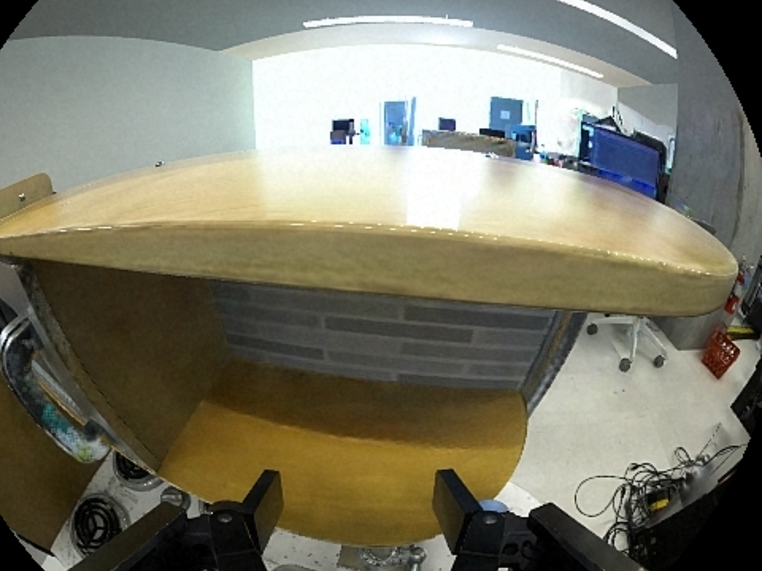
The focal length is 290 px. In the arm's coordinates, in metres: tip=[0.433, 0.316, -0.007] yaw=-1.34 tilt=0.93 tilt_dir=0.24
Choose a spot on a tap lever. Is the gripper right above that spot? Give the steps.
Tap lever: pixel (415, 565)
Going straight down, the gripper lands at: (357, 512)
Gap right in the image ≈ 0.067 m
Gap up in the image ≈ -0.023 m
Image right, in the arm's axes = (cos(yaw), sin(yaw)) = (cos(-1.34), sin(-1.34)) = (0.229, -0.973)
Image up, in the arm's axes = (-sin(yaw), cos(yaw)) = (0.973, 0.229)
Move = gap right · image right + gap up · image up = 0.067 · (0.229, -0.973) + (-0.023) · (0.973, 0.229) = (-0.007, -0.070) m
Goal = tip + move = (0.433, 0.316) + (-0.007, -0.070) = (0.426, 0.246) m
Distance to move = √((-0.007)² + (-0.070)²) = 0.070 m
Lined up (within 0.02 m)? 0.070 ≥ 0.02, so no
